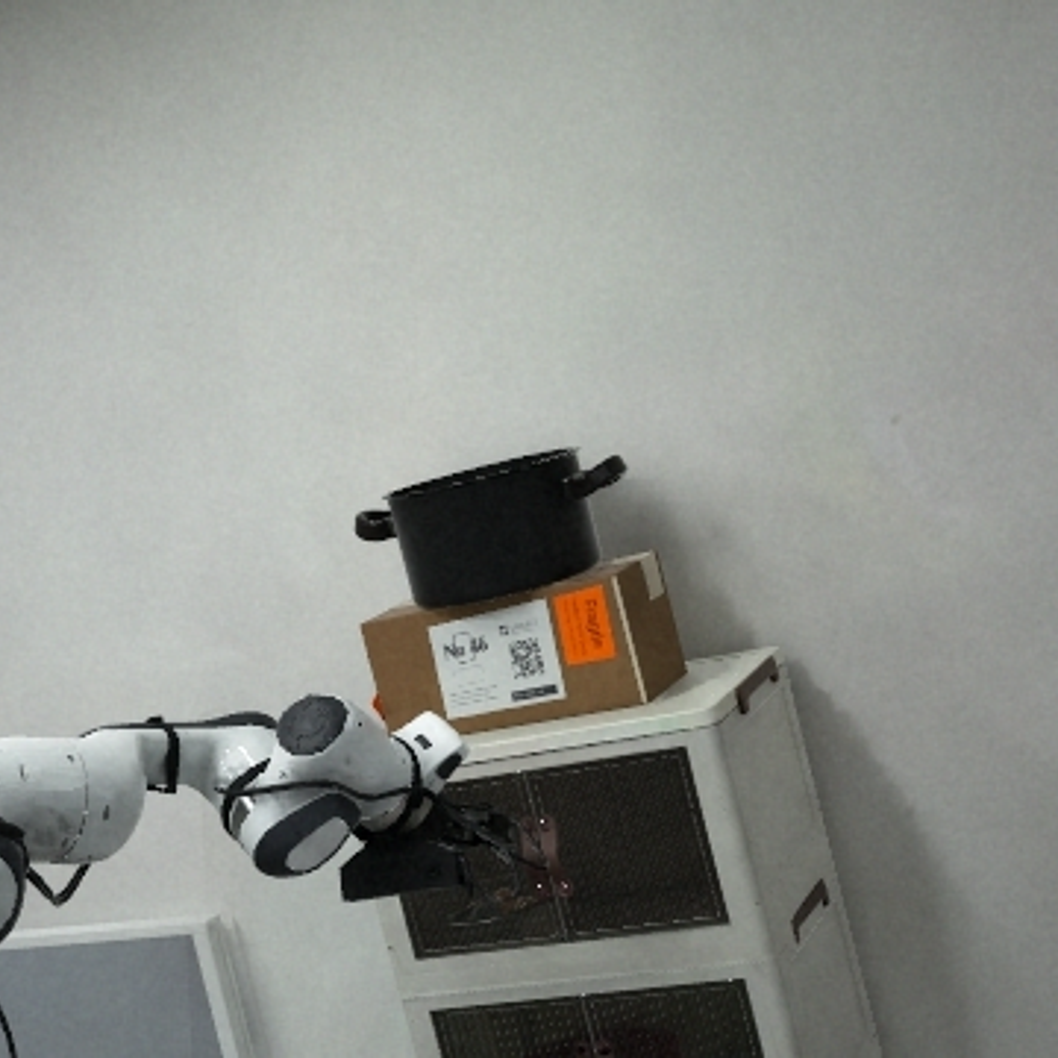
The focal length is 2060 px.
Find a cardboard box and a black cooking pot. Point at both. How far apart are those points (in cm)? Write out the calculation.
Cardboard box: at (501, 665), depth ≈ 237.9 cm
Black cooking pot: at (477, 551), depth ≈ 233.1 cm
Gap in the image plane ≈ 13.6 cm
Depth gap = 237.9 − 233.1 = 4.8 cm
Distance = √(gap in the image plane² + depth gap²) = √(13.6² + 4.8²) = 14.4 cm
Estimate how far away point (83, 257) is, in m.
2.88
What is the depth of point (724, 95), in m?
2.40
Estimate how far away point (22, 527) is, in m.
3.02
